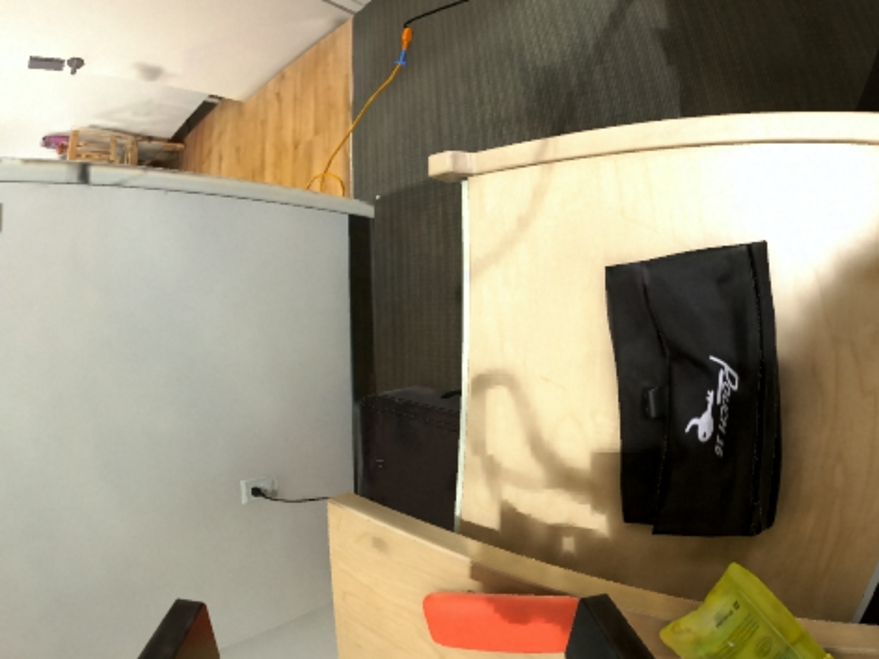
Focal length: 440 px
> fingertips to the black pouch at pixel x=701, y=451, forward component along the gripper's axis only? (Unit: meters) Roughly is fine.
0.10 meters.
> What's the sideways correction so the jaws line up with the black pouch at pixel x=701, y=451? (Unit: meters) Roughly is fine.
0.17 meters to the right.
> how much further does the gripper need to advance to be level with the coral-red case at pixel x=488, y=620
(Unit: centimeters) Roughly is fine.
12 centimeters.
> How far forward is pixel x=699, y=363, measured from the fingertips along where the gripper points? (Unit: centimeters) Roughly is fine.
11 centimeters.
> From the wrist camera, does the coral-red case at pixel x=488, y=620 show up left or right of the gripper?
Right.
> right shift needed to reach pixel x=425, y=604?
Yep.
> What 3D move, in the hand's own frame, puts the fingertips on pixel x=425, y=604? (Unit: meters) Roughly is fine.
0.03 meters to the right, 0.13 meters down, 0.16 meters forward.
